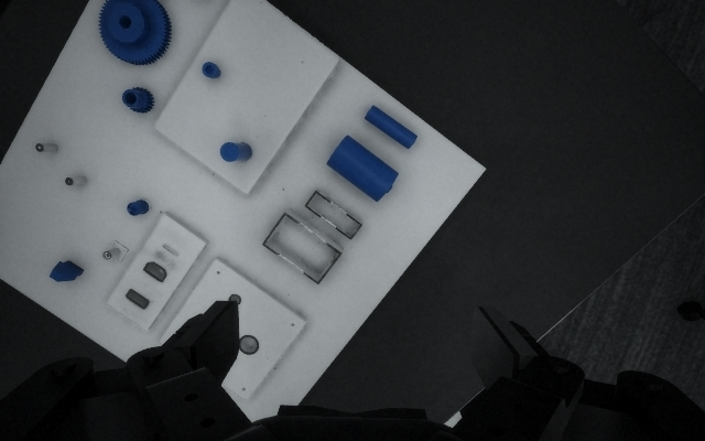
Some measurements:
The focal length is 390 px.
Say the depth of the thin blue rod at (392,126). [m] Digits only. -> 0.352
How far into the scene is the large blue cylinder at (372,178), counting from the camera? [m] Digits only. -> 0.342
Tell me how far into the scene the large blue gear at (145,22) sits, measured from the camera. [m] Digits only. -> 0.343
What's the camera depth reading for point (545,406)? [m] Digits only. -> 0.075
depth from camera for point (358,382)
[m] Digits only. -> 0.420
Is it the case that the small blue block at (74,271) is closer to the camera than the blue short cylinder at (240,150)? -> no
